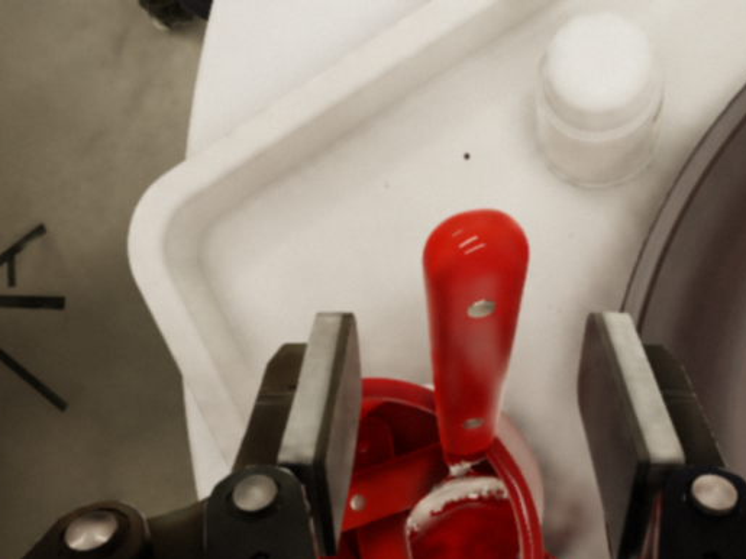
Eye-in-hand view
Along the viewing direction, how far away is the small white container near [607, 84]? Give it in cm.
Approximately 20.0 centimetres.

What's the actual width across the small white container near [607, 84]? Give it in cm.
Best guess: 3.7 centimetres.

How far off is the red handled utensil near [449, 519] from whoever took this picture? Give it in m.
The red handled utensil near [449, 519] sits about 0.250 metres away.

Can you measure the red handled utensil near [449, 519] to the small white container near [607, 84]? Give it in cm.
Somewhere around 14.8 centimetres.

